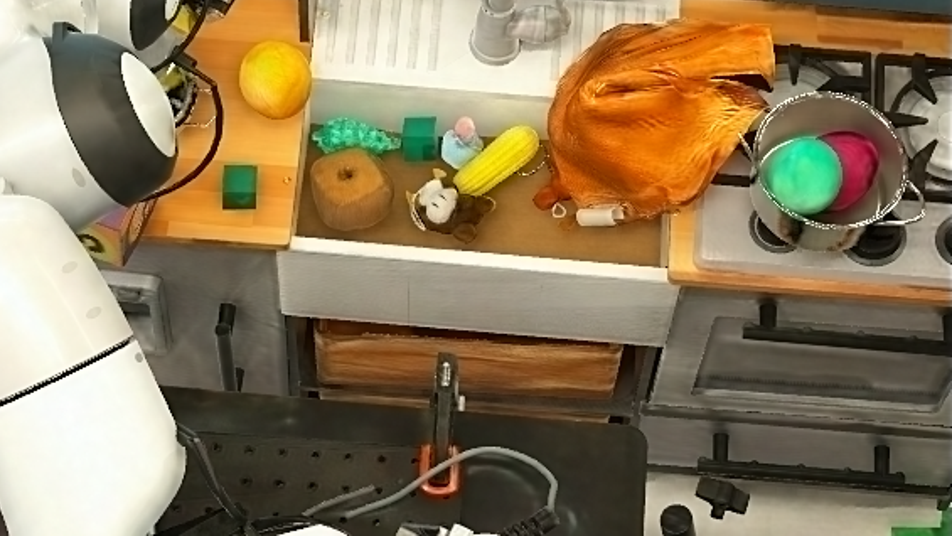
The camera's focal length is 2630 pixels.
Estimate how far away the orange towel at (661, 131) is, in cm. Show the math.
Physical size ≈ 16.7 cm
Edge pixels: (661, 22), (661, 214)
Size in the image = 214 - 22 = 192 px
Depth = focal length × physical size / size in the image = 2630 × 16.7 / 192 = 228.8 cm
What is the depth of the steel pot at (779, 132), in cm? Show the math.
Physical size ≈ 13.4 cm
Edge pixels: (751, 199), (901, 141)
Size in the image = √((901 - 751)² + (199 - 141)²) = 161 px
Depth = focal length × physical size / size in the image = 2630 × 13.4 / 161 = 218.9 cm
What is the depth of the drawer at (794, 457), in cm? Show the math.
Physical size ≈ 5.1 cm
Edge pixels: (793, 479), (797, 428)
Size in the image = √((797 - 793)² + (479 - 428)²) = 51 px
Depth = focal length × physical size / size in the image = 2630 × 5.1 / 51 = 263.0 cm
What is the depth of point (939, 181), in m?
2.260
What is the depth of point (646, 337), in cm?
237.4
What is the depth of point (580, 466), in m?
2.025
